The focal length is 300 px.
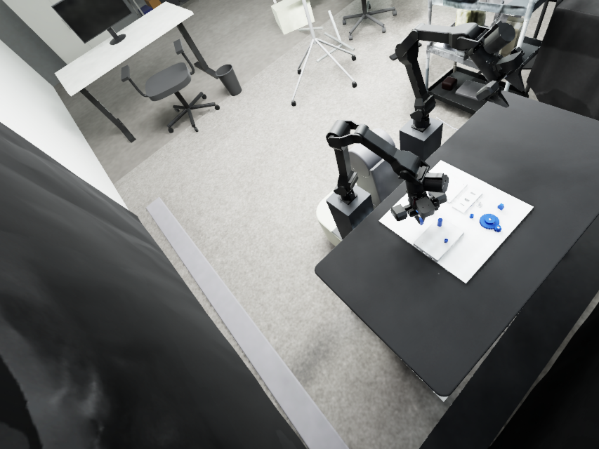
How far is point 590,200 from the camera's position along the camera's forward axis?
0.942 meters

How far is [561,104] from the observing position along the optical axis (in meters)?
1.805

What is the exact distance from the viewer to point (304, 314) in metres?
1.915

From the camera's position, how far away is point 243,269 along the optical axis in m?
2.248

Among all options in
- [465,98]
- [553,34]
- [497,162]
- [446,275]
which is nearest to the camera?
[446,275]

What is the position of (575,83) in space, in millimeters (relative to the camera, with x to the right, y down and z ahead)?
(1668, -852, 1671)

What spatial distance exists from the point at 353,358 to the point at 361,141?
1.302 meters

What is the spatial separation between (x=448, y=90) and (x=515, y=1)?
2.619 ft

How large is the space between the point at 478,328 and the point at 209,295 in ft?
5.901

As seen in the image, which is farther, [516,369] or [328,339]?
[328,339]

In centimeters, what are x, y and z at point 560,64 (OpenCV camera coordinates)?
(157.0, -96.3, 167.3)

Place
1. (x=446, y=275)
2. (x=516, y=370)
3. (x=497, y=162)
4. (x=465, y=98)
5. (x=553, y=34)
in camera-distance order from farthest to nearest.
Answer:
1. (x=465, y=98)
2. (x=553, y=34)
3. (x=516, y=370)
4. (x=497, y=162)
5. (x=446, y=275)

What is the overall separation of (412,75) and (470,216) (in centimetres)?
60.4

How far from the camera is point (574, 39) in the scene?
1.542m

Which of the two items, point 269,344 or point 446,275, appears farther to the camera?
point 269,344

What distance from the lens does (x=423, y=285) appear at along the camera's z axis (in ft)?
3.226

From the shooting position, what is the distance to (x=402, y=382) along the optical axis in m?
1.546

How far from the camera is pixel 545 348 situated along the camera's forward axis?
1.401m

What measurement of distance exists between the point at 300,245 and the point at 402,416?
1209 millimetres

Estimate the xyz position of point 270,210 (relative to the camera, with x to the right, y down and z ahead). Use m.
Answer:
(-0.230, -0.118, 2.460)

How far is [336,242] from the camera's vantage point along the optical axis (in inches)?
74.84

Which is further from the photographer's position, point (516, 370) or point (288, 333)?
point (288, 333)

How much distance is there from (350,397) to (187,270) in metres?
1.521
